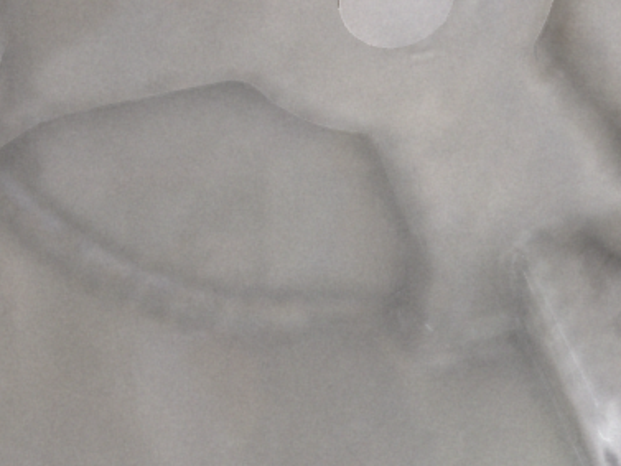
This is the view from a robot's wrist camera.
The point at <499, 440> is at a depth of 0.30 m.
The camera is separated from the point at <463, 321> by 0.32 m.
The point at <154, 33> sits 0.25 m from the camera.
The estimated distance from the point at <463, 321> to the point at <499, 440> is 0.03 m.
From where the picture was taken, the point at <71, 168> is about 0.29 m away.
